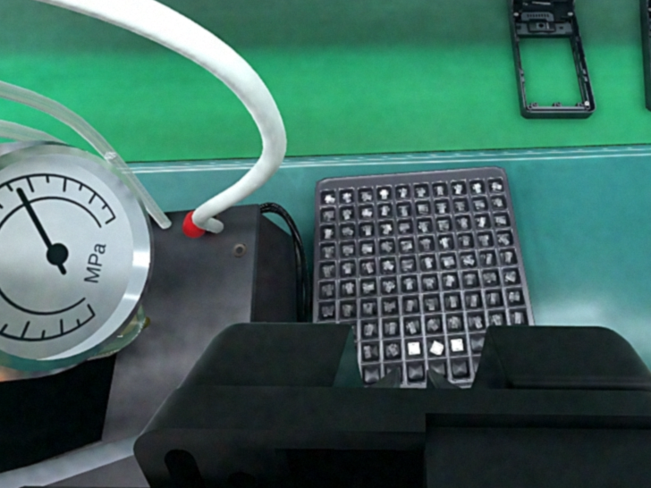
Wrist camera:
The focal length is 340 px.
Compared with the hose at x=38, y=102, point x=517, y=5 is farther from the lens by 6.8 inches.
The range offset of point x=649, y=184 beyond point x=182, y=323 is 1.4 inches.
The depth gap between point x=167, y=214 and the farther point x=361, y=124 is 4.5 inches.
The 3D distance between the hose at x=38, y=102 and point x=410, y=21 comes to 13.6 inches.
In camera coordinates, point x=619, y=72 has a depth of 10.7 inches.
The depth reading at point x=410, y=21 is 13.6 inches.
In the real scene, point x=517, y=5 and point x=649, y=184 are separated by 9.6 inches, point to point.
